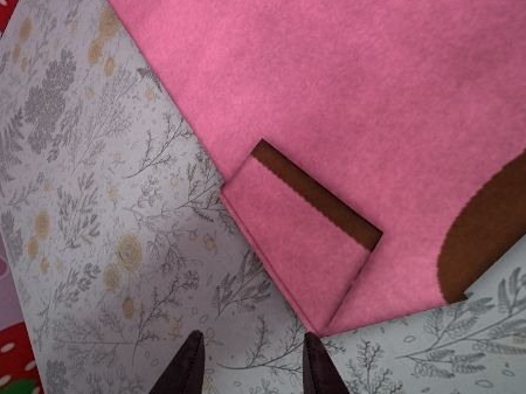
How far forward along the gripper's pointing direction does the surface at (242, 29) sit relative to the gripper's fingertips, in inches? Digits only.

7.5

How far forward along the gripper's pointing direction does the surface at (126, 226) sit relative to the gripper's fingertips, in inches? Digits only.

7.3

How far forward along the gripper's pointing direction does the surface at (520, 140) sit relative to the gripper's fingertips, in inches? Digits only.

3.0

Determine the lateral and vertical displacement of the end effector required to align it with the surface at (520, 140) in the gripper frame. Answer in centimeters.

right: 13.2, then up: 4.7

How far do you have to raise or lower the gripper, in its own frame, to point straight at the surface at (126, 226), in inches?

down: 3.0

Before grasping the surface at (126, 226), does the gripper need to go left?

Yes.

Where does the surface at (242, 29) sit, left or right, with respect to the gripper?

left

